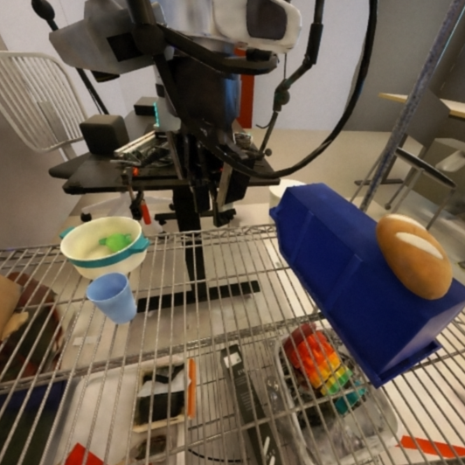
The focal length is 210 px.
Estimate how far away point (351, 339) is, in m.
0.325
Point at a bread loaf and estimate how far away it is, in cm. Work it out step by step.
Position in the image: (423, 276)
Edge pixels: (381, 218), (446, 292)
Size in the image = sqrt((446 - 381)^2 + (292 - 218)^2) = 98 px
Real size: about 11.5 cm
Distance = focal length * real size / size in the image = 210 * 11.5 / 98 = 24.6 cm
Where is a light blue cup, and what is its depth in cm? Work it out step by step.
Position in the image: (110, 295)
Edge pixels: (97, 278), (135, 315)
Size in the image = sqrt((135 - 97)^2 + (315 - 278)^2) = 53 px
Real size: about 8.0 cm
Distance = focal length * real size / size in the image = 210 * 8.0 / 53 = 31.7 cm
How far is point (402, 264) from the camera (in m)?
0.244
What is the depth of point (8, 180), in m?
1.138
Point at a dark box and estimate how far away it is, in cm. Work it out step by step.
Position in the image: (98, 142)
Edge pixels: (85, 141), (125, 125)
Size in the image = sqrt((125 - 85)^2 + (141 - 125)^2) = 43 px
Real size: about 15.3 cm
Distance = focal length * real size / size in the image = 210 * 15.3 / 43 = 74.7 cm
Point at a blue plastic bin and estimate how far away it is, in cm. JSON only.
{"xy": [332, 280], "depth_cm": 34.6}
